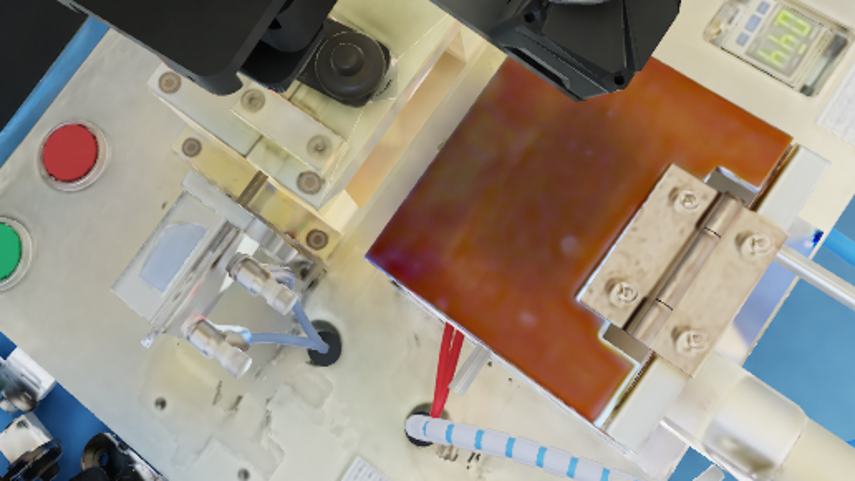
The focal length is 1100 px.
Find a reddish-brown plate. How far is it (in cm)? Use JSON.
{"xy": [542, 166], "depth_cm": 34.6}
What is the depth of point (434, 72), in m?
0.43
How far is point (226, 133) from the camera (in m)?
0.39
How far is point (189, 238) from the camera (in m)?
0.36
